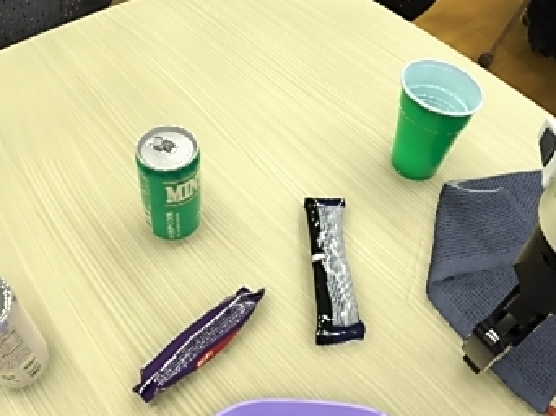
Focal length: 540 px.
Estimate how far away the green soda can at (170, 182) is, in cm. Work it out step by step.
Physical size ≈ 5.6 cm
Opposite edges: (138, 182), (201, 182)
Size in pixels = 201 - 138 = 63 px
Depth = focal length * physical size / size in pixels = 540 * 5.6 / 63 = 48.0 cm
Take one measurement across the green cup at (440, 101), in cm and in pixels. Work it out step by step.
Physical size ≈ 12.8 cm
Opposite edges: (431, 176), (445, 61)
Size in pixels = sqrt((445 - 431)^2 + (176 - 61)^2) = 116 px
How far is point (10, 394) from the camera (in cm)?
38.9
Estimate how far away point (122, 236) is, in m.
0.513
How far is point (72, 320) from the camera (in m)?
0.445
